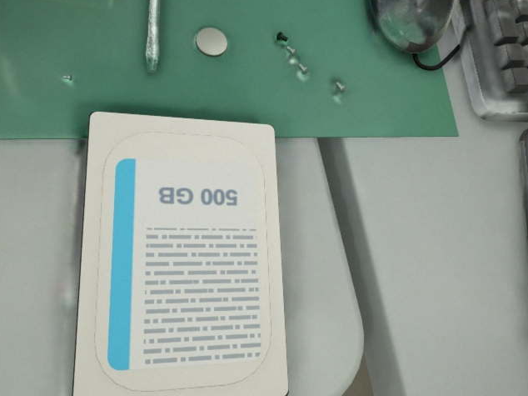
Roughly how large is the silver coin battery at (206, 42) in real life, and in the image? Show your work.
Actual size ≈ 2.0 cm
Edge pixels: (195, 42), (227, 42)
Apparent size = 227 - 195 = 32 px
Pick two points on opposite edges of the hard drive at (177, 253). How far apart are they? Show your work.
Actual size ≈ 9.9 cm
Edge pixels: (80, 253), (281, 253)
Apparent size = 281 - 80 = 201 px
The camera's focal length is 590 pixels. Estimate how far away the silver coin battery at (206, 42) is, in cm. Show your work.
Distance from the camera = focal length · actual size / apparent size = 590 · 2.0 / 32 = 36.9 cm
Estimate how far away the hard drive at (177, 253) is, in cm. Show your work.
Distance from the camera = focal length · actual size / apparent size = 590 · 9.9 / 201 = 29.1 cm
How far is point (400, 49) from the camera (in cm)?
41.6
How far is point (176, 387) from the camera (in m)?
0.274
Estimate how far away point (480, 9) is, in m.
0.439
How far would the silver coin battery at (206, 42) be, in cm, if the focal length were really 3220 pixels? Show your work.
Distance from the camera = focal length · actual size / apparent size = 3220 · 2.0 / 32 = 201.2 cm
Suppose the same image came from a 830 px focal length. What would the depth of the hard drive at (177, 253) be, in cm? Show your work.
Distance from the camera = focal length · actual size / apparent size = 830 · 9.9 / 201 = 40.9 cm
